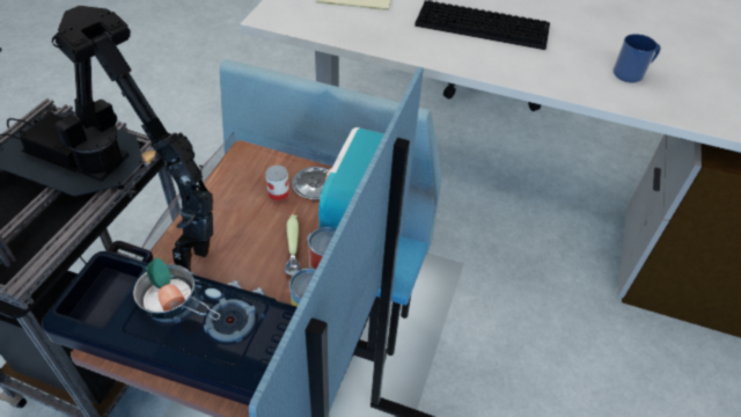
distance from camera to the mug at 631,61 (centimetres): 152
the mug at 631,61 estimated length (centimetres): 12
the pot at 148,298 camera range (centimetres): 104
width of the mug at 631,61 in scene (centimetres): 8
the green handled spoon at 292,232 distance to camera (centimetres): 120
